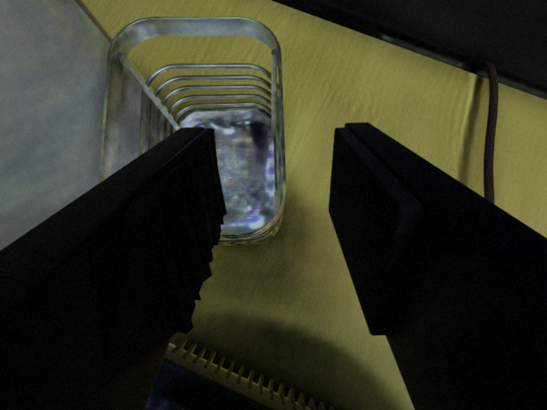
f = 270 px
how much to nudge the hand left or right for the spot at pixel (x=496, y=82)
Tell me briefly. Looks like 17.7 cm right.
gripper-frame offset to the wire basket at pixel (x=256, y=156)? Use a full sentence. Move the gripper 1.5 cm left, 3.7 cm down and 12.7 cm forward.
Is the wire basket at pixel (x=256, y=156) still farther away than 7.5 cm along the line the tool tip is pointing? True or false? True
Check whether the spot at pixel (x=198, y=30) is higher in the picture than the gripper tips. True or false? True.
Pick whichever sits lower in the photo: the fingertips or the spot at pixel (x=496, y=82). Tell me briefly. The fingertips are lower in the photo.
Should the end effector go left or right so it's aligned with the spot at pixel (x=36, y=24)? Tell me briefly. From what I can see, left.
